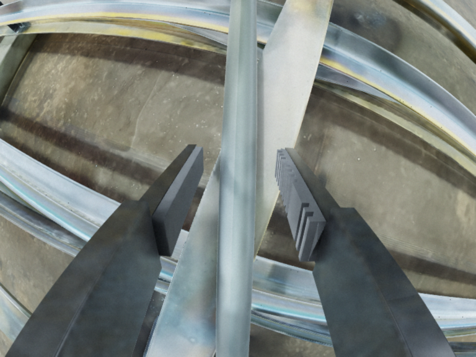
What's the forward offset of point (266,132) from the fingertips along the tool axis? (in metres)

~0.036 m.

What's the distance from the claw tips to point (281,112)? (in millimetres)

~52 mm.

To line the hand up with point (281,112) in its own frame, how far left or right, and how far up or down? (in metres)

Right by 0.024 m / up by 0.015 m.

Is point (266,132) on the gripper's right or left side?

Right.

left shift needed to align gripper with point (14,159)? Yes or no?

Yes.

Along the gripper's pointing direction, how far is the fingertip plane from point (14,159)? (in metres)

~0.116 m.

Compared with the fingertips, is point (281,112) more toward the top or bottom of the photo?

Top.

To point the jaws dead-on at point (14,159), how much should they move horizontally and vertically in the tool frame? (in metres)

Left by 0.327 m / down by 0.033 m.

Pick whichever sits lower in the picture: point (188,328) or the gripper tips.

Point (188,328).

